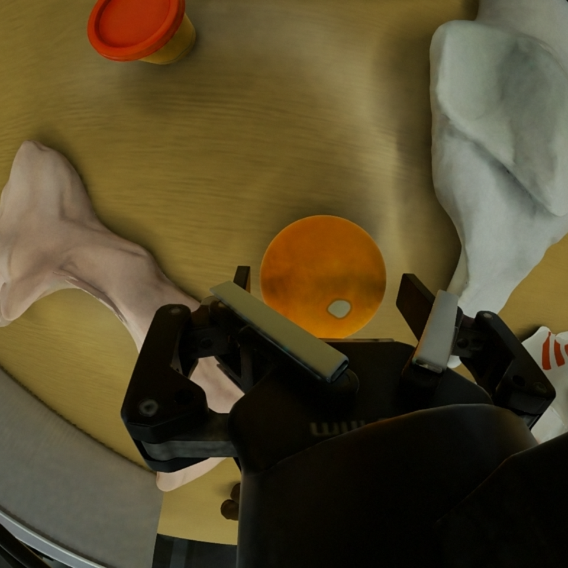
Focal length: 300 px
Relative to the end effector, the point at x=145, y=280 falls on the left.
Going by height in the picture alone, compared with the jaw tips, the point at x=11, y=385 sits lower.
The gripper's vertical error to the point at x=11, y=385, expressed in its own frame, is 14 cm down.
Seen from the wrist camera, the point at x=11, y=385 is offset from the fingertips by 36 cm left.
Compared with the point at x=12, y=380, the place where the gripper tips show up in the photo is higher.
